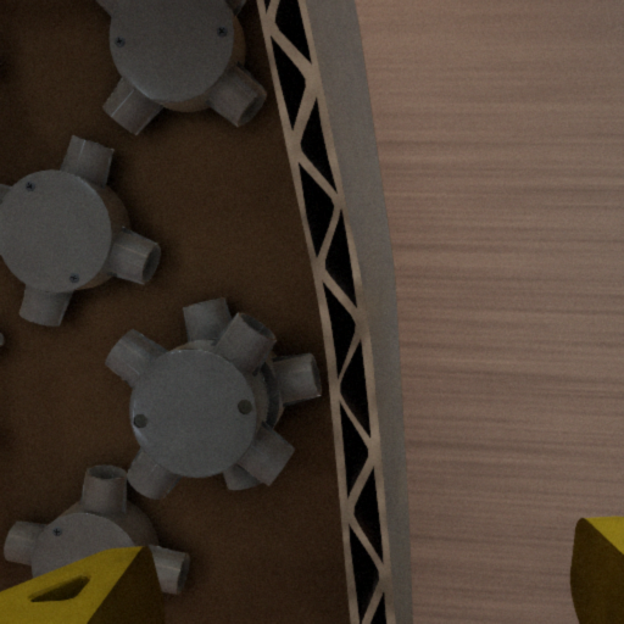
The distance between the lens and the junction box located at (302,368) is 14.1 inches.
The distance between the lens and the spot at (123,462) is 15.7 inches.
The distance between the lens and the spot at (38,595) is 3.1 inches.
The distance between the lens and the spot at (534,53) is 14.0 inches.
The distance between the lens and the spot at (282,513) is 15.4 inches.
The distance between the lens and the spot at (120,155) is 15.0 inches.
